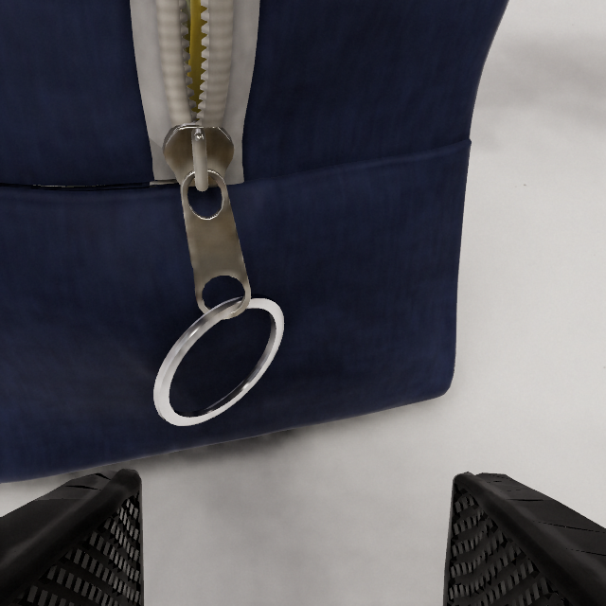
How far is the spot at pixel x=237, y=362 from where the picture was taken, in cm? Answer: Approximately 12.1 cm
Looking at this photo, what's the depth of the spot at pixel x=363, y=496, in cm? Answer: Approximately 15.3 cm
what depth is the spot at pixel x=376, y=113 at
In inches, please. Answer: Approximately 4.0 in
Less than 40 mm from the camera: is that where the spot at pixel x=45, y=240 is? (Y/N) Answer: N
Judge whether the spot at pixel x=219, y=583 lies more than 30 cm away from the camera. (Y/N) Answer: N
